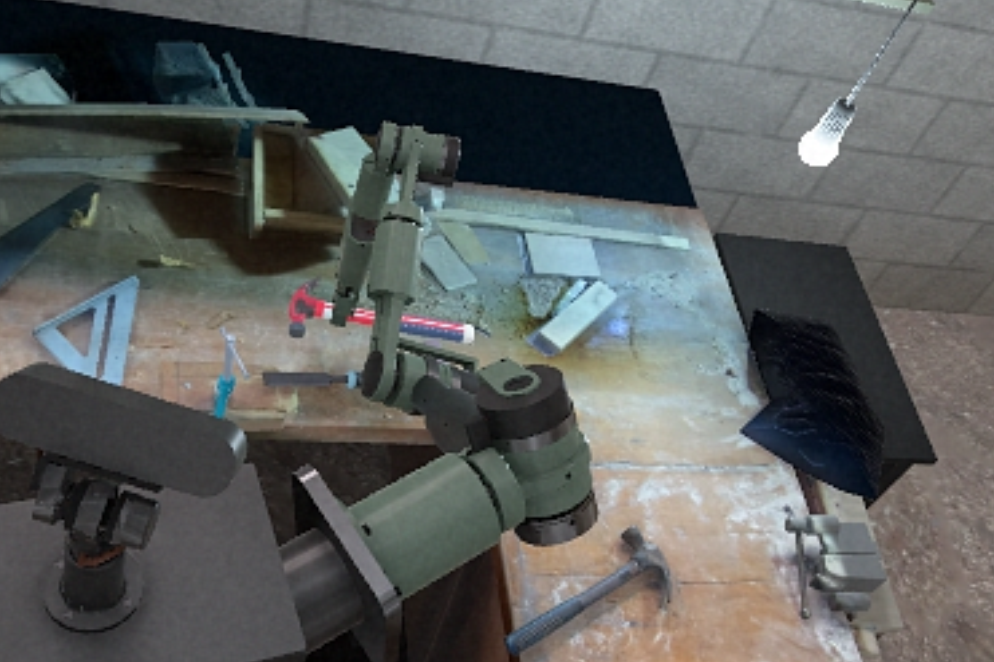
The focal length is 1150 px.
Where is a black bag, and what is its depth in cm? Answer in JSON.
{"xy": [837, 427], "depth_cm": 201.3}
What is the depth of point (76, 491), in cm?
72.4
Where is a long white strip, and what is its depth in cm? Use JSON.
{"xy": [612, 234], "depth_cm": 217.4}
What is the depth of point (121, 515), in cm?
72.4
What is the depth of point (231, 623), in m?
0.836
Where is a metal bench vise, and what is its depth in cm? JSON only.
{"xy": [842, 542], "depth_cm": 182.3}
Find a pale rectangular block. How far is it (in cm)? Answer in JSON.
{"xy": [577, 312], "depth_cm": 200.7}
